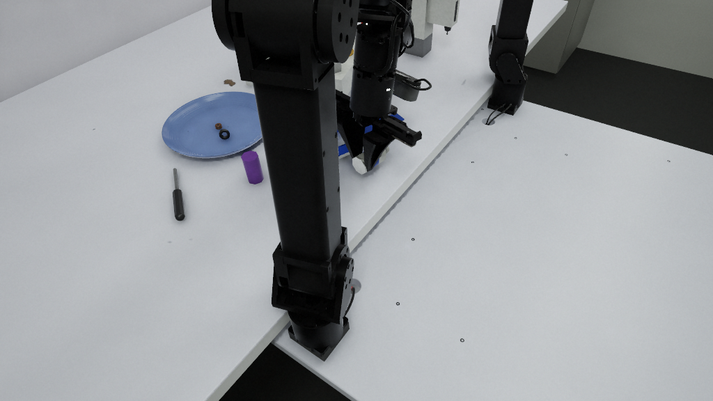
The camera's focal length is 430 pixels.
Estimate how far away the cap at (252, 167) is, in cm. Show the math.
Physical span ≈ 5.3 cm
Endpoints: (247, 151), (257, 183)
Span in pixels = √((257 − 247)² + (183 − 151)²) = 34 px
Depth = focal length × physical span / span in pixels = 430 × 5.3 / 34 = 67.0 cm
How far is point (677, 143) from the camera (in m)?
1.943
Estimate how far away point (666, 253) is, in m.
0.605
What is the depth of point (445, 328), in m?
0.540
